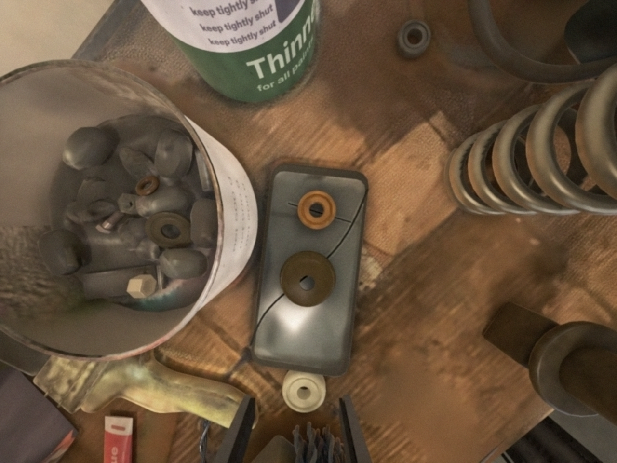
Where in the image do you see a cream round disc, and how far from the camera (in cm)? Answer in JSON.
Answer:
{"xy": [318, 384], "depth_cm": 17.1}

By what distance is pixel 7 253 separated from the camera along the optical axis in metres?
0.127

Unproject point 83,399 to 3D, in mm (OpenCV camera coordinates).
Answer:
(-183, 136, 169)

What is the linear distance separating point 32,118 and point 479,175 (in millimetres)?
272

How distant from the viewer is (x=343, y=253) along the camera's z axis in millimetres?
161

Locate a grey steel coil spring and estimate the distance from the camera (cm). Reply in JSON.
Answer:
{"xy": [537, 160], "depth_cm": 9.8}

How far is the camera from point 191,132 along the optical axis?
99 millimetres

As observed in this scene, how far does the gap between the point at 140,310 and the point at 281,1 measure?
0.206 meters

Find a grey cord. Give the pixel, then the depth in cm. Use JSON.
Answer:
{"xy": [511, 64], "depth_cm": 10.8}

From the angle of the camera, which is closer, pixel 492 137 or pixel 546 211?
pixel 546 211

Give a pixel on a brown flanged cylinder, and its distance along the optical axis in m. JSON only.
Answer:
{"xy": [575, 359], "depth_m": 0.121}

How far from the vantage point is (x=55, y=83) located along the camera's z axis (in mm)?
110

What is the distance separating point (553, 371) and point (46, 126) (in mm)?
342

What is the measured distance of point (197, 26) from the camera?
3.99 inches

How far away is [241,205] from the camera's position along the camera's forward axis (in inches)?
5.26

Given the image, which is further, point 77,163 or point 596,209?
point 77,163

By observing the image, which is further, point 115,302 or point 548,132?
point 115,302

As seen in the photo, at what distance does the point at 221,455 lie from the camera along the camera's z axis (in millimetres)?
93

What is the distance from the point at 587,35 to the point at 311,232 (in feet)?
0.626

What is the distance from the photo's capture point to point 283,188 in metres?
0.159

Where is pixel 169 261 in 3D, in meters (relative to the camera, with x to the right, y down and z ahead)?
(-0.085, 0.018, 0.128)
